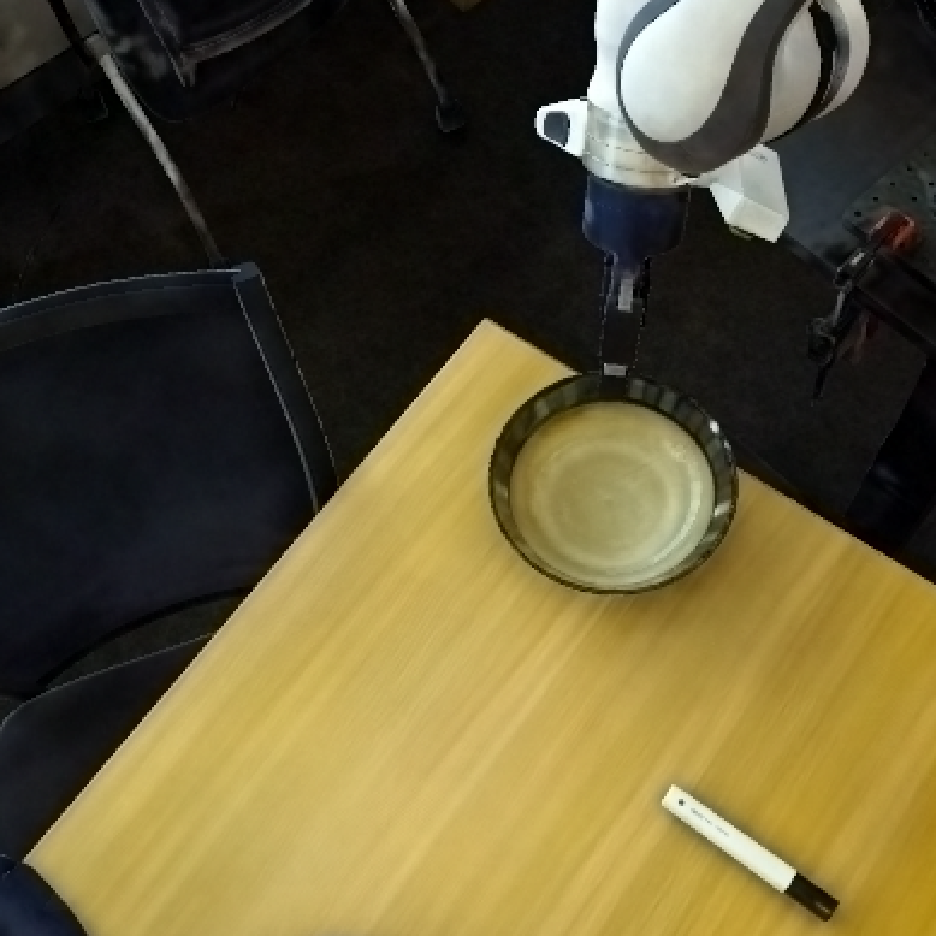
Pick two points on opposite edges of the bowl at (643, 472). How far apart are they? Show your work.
Real span ≈ 20.1 cm
Edge pixels: (488, 482), (738, 482)
Apparent span = 738 - 488 = 250 px
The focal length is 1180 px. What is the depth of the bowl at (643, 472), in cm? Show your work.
Distance = focal length · real span / apparent span = 1180 · 20.1 / 250 = 94.9 cm
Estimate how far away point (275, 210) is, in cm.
209.4
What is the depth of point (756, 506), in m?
1.002
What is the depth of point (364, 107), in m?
2.181
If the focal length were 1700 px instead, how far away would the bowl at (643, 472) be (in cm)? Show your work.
Distance = focal length · real span / apparent span = 1700 · 20.1 / 250 = 136.7 cm
